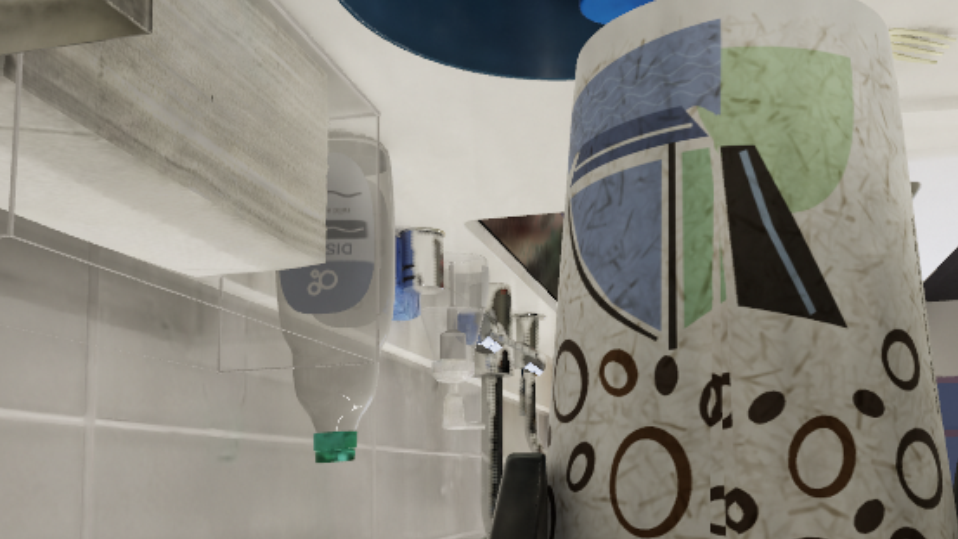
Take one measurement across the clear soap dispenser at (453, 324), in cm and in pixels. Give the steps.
True size ~ 18.4 cm
Opposite edges: (449, 429), (456, 253)
Size in the image = sqrt((456 - 449)**2 + (429 - 253)**2) = 176 px
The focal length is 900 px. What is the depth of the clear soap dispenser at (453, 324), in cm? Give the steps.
Distance from the camera = focal length * true size / size in the image = 900 * 18.4 / 176 = 94.1 cm
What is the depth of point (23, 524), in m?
0.45
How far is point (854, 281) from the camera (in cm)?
14.2
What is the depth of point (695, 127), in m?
0.15
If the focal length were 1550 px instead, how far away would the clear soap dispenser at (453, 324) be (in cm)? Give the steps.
Distance from the camera = focal length * true size / size in the image = 1550 * 18.4 / 176 = 162.0 cm
